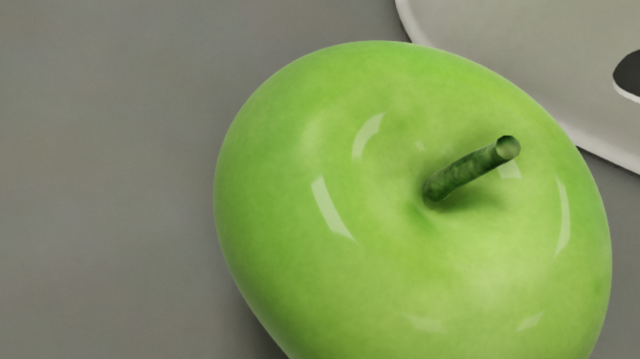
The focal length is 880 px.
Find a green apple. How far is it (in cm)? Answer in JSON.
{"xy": [501, 242], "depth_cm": 14.7}
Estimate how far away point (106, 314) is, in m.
0.188
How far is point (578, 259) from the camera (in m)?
0.150
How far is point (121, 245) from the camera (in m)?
0.198
